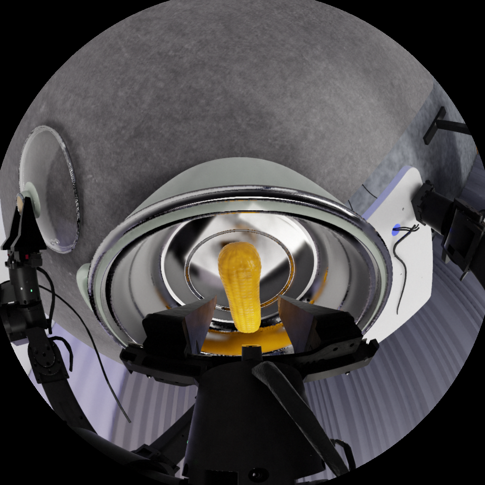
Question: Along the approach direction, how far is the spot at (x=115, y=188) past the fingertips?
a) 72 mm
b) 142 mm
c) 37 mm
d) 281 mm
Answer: c)

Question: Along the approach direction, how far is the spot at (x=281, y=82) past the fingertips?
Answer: 14 mm

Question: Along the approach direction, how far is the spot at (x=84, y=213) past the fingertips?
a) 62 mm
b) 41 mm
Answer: b)

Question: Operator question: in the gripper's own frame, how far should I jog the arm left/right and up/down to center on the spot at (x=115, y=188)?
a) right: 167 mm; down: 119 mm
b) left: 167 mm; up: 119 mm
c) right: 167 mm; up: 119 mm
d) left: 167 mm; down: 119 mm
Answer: b)

